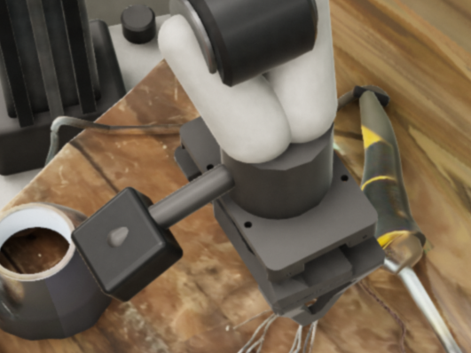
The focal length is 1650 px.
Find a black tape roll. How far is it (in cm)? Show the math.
Position in the image: (78, 309)
Endpoints: (25, 339), (60, 204)
Apparent size = √((60 − 25)² + (339 − 204)²) = 139 px
True size ≈ 8.2 cm
Depth = focal length × true size / apparent size = 1650 × 8.2 / 139 = 97.3 cm
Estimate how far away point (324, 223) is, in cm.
84.1
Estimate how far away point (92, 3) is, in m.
2.20
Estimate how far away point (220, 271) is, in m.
1.00
